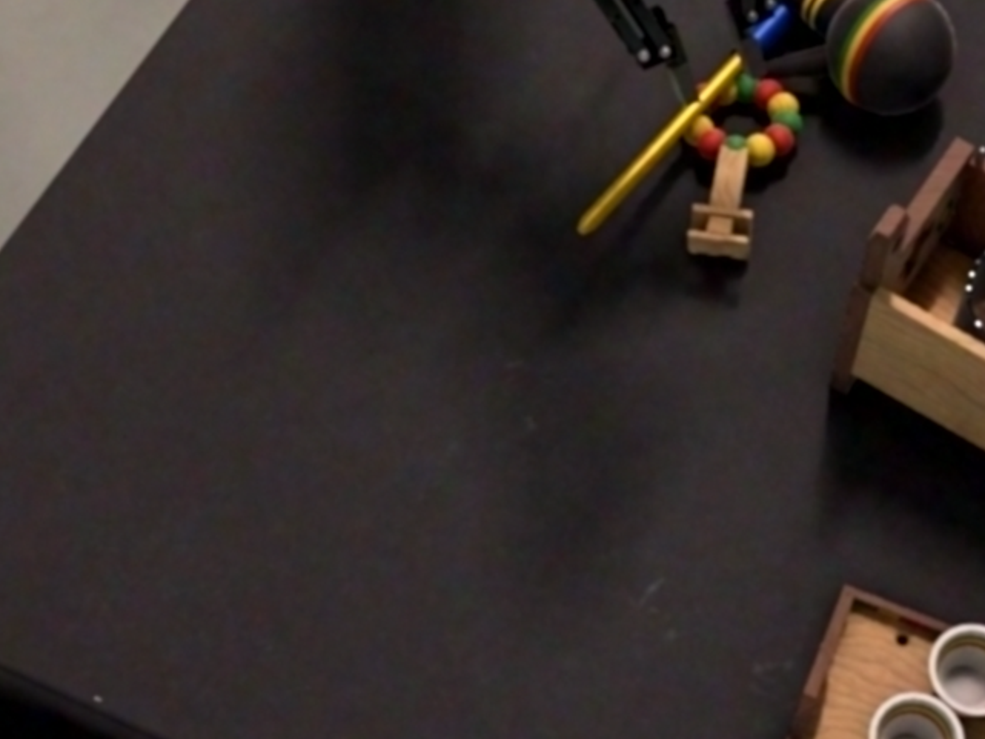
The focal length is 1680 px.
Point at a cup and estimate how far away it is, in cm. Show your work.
Position in the image: (961, 655)
Endpoints: (975, 625), (975, 715)
Size in pixels = 715 − 625 = 90 px
Actual size ≈ 3.9 cm
Distance = focal length × actual size / size in pixels = 1680 × 3.9 / 90 = 72.8 cm
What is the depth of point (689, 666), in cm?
75.5
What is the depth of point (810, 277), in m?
0.85
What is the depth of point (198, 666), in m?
0.74
